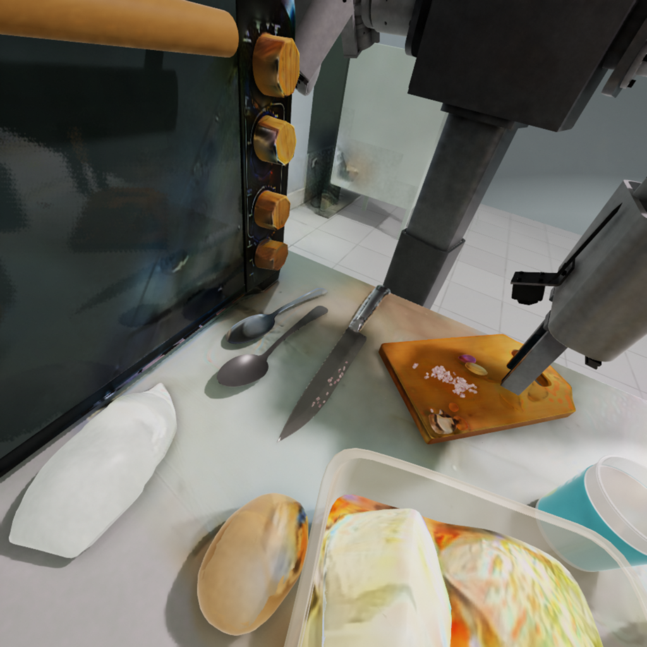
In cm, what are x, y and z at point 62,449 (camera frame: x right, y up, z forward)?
(-20.1, -9.7, 23.2)

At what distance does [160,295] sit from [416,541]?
279 millimetres

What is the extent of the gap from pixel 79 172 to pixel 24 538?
23.8 cm

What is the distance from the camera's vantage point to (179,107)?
221mm

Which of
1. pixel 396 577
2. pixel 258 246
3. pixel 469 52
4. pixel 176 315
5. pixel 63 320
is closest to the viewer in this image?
pixel 396 577

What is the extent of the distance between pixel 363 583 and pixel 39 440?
261 mm

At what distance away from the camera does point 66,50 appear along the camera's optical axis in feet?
0.511

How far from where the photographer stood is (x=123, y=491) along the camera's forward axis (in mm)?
221

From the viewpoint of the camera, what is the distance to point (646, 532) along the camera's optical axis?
0.781ft

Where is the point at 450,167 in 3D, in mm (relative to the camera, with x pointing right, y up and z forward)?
(283, 347, 668)

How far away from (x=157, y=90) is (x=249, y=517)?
294mm

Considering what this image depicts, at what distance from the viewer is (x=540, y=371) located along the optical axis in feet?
0.943

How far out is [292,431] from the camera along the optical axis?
302mm

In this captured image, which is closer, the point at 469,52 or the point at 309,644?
the point at 309,644

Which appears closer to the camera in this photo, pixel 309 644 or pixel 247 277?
pixel 309 644

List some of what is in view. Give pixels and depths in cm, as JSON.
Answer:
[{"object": "large kitchen knife", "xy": [320, 380], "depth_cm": 34.9}, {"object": "metal spoon", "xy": [247, 369], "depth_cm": 34.7}, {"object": "food scrap", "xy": [440, 425], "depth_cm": 31.2}, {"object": "potato", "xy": [270, 528], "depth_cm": 19.5}, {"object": "grey spoon", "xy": [247, 333], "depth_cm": 38.9}, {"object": "white packet", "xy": [119, 453], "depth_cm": 22.7}]

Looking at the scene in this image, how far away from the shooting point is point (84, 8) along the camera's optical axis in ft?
0.403

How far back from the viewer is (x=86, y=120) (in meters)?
0.176
